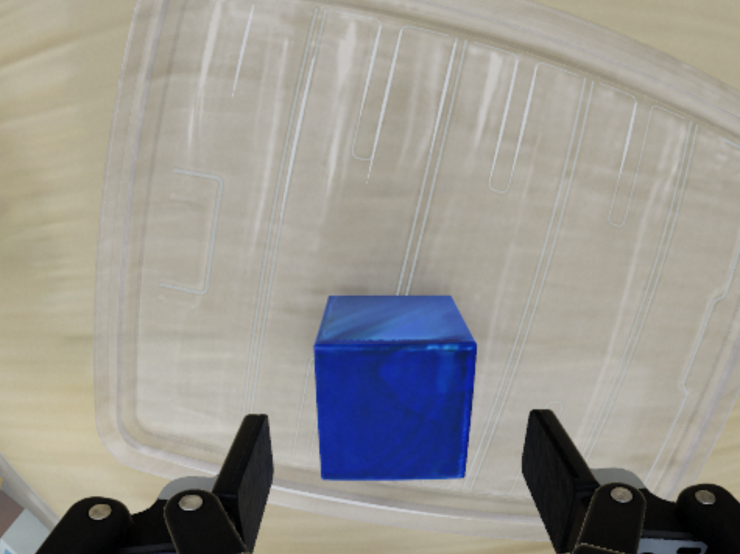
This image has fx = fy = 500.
The blue block near (366, 366) appears at a camera distance of 15 centimeters.
The z-distance from the camera to the spot at pixel (398, 420) is 15 centimeters.
Of the spot at pixel (539, 417) and the spot at pixel (59, 81), nearest the camera position is the spot at pixel (539, 417).
The distance from the camera to the spot at pixel (465, 368) is 15 centimeters.
From where the picture was taken, the spot at pixel (318, 386) is about 15 centimeters away.
The depth at the spot at pixel (384, 338) is 15 centimeters.
